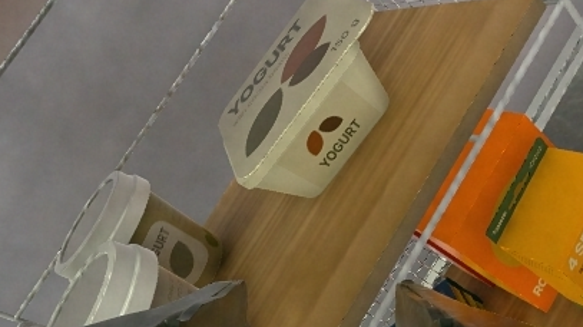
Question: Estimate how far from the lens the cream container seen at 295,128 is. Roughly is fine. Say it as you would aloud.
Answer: twenty-two centimetres

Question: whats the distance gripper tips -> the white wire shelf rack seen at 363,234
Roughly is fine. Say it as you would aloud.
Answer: nine centimetres

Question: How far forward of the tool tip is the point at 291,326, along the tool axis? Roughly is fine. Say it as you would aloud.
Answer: five centimetres

